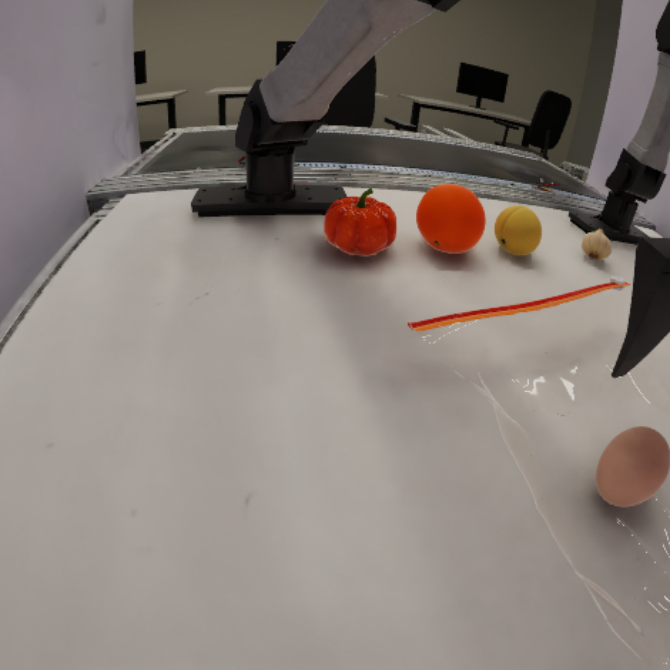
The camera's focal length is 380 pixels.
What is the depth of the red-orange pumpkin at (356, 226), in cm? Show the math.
Real size ≈ 7.3 cm
Edge pixels: (326, 238), (394, 213)
Size in the image = √((394 − 326)² + (238 − 213)²) = 72 px
Distance from the camera = focal length × real size / size in the image = 380 × 7.3 / 72 = 38.5 cm
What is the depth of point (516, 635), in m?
0.122
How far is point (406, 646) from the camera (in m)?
0.124
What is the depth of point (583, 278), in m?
0.400
